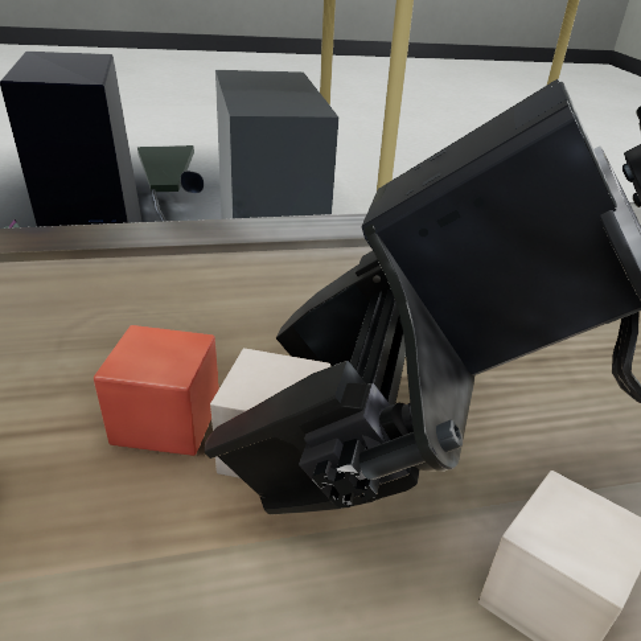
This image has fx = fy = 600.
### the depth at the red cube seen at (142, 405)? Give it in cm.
around 18.1 centimeters

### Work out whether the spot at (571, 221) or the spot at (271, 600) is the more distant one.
the spot at (271, 600)

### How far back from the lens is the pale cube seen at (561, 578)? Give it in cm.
around 12.7 centimeters

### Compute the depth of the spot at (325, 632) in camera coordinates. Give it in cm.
around 14.2 centimeters

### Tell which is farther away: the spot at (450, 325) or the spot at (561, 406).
the spot at (561, 406)

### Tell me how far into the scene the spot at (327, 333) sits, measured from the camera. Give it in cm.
around 19.6 centimeters

